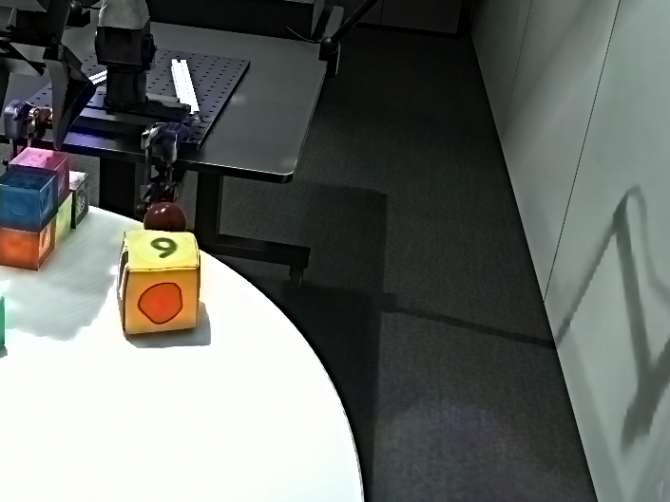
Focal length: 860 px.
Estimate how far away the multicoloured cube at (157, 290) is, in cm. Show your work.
Actual size ≈ 10.8 cm
Endpoints: (156, 332), (160, 230)
Size in the image = √((160 − 156)² + (332 − 230)²) = 102 px
Depth = focal length × actual size / size in the image = 860 × 10.8 / 102 = 91.1 cm
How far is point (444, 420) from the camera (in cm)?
191.9
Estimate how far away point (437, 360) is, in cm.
212.9
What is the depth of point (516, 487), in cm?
174.8
